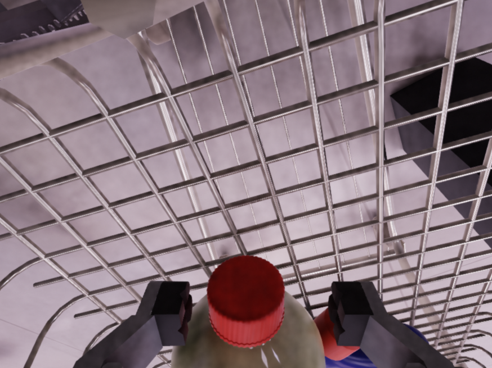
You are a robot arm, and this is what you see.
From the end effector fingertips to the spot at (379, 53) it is 9 centimetres.
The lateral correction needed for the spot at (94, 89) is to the left.
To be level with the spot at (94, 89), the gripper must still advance 2 centimetres.
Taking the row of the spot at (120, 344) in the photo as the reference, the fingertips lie above it.
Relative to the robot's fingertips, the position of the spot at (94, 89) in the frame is higher.
